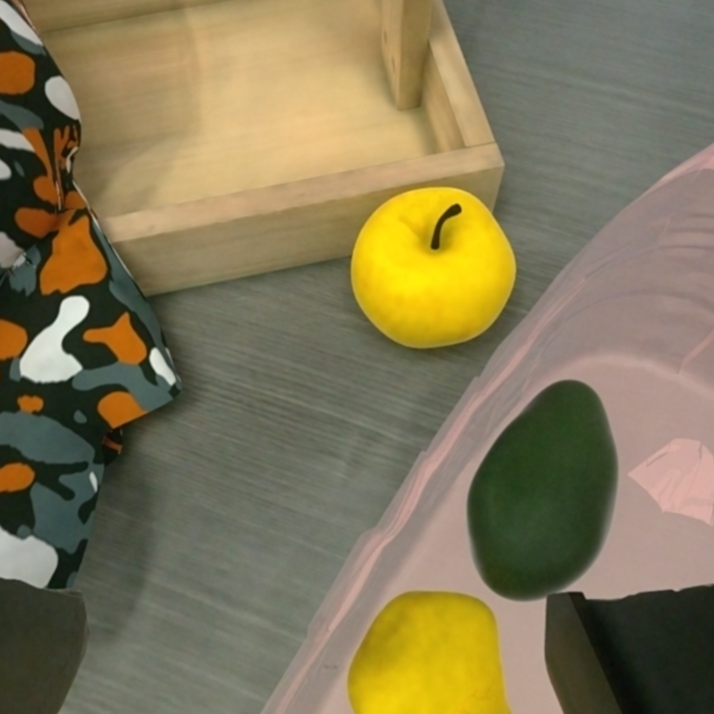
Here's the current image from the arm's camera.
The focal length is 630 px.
1. is the yellow fruit at (422,266) over 0.03 m wide
Yes.
2. How far away does the yellow fruit at (422,266) sit from the point where this was shot, in m? Tell me briefly.
Depth: 0.277 m.
